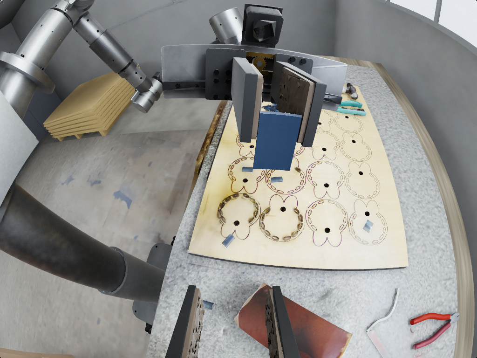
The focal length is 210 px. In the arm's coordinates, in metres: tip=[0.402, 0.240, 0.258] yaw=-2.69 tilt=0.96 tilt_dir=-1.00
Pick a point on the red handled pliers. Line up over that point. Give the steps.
Red handled pliers: pixel (415, 320)
Where the gripper would land: (256, 304)
Offset right in the picture ≈ 0.279 m
Offset up in the picture ≈ -0.087 m
Picture right, in the arm's axes = (cos(yaw), sin(yaw)) = (cos(-2.69), sin(-2.69)) = (-0.900, -0.436)
Picture up, in the arm's axes = (-sin(yaw), cos(yaw)) = (0.436, -0.900)
Move = offset right × picture right + offset up × picture up = 0.279 × (-0.900, -0.436) + (-0.087) × (0.436, -0.900) = (-0.289, -0.043) m
New position = tip + move = (0.402, 0.240) + (-0.289, -0.043) = (0.113, 0.197) m
Distance to move = √((-0.289)² + (-0.043)²) = 0.292 m
Already lined up (within 0.02 m)? 0.292 ≥ 0.02, so no
